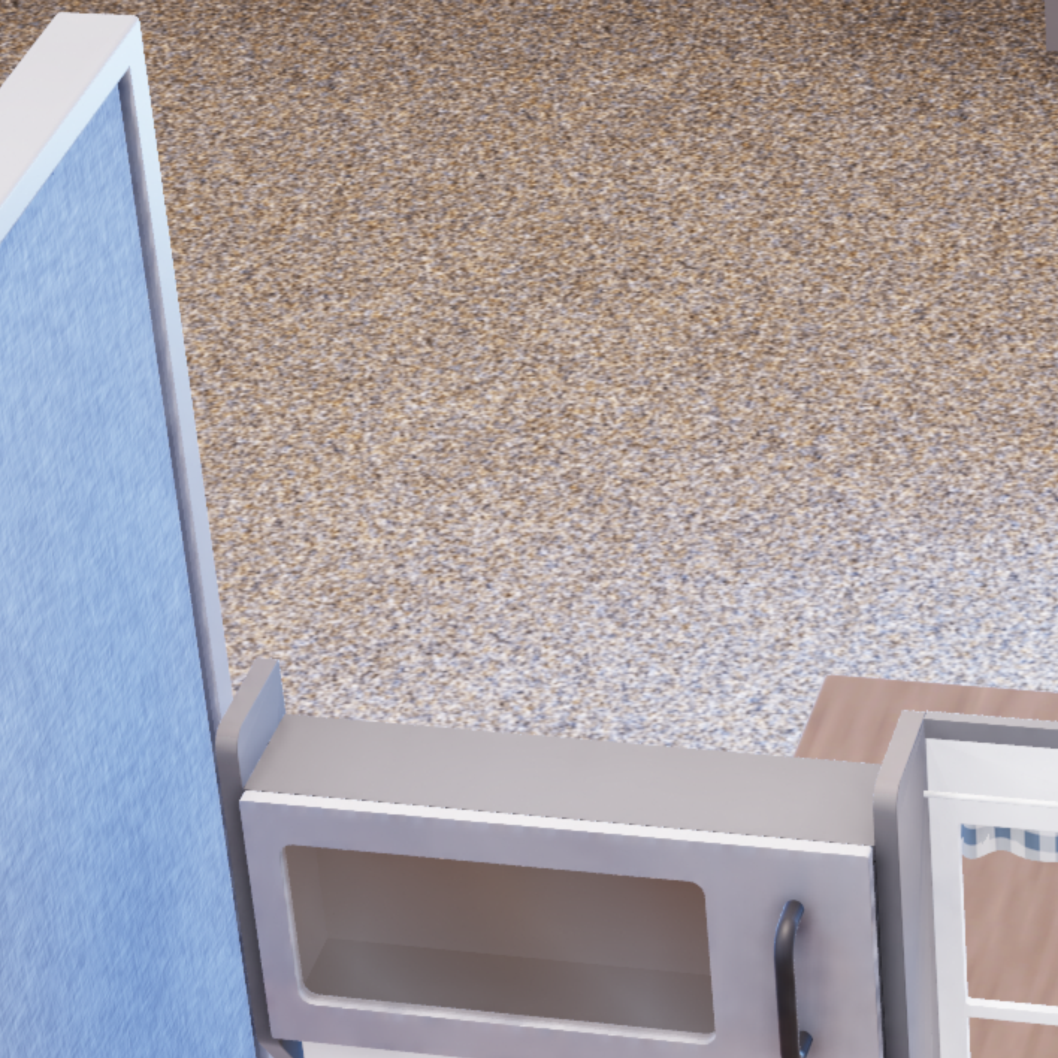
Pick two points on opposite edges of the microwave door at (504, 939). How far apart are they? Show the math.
Real size ≈ 32.1 cm
Opposite edges: (255, 917), (878, 974)
Apparent size = √((878 − 255)² + (974 − 917)²) = 626 px
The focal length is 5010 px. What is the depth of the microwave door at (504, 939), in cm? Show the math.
Depth = focal length × real size / apparent size = 5010 × 32.1 / 626 = 256.9 cm
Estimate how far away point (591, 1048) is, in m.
2.53
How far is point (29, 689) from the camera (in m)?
2.47
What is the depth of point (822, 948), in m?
2.45
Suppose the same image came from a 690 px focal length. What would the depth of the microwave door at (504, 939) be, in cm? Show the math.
Depth = focal length × real size / apparent size = 690 × 32.1 / 626 = 35.4 cm
